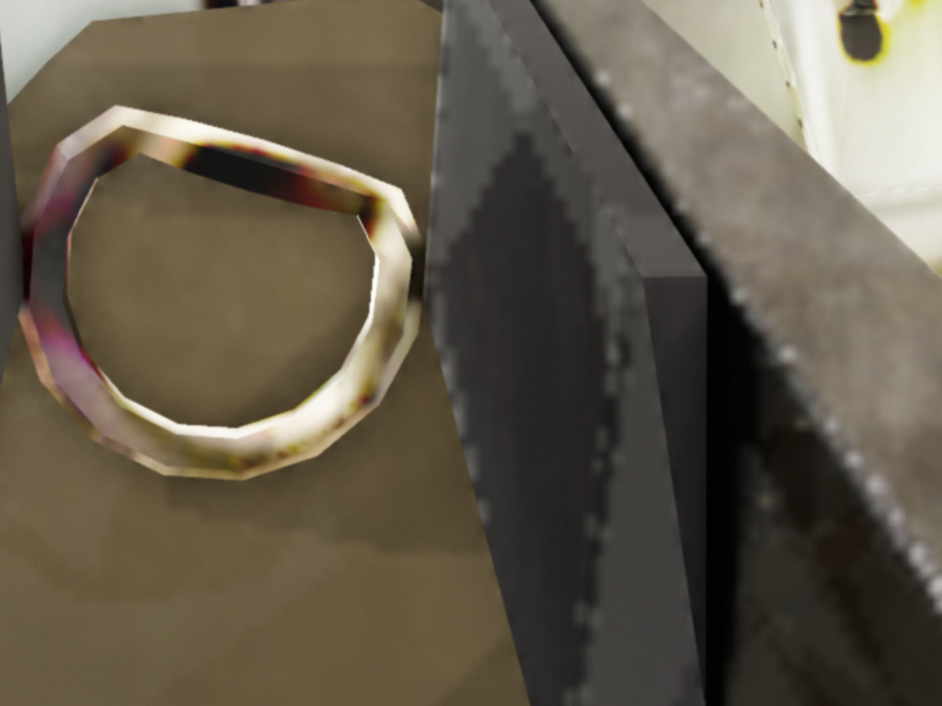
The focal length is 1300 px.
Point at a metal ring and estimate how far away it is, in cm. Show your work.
Pixel: (381, 226)
Edges: (21, 245), (399, 367)
Apparent span = √((399 - 21)² + (367 - 245)²) = 397 px
True span ≈ 2.5 cm
Depth = focal length · true span / apparent span = 1300 · 2.5 / 397 = 8.2 cm
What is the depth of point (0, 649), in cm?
11.9
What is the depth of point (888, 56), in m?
0.131
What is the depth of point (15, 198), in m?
0.079
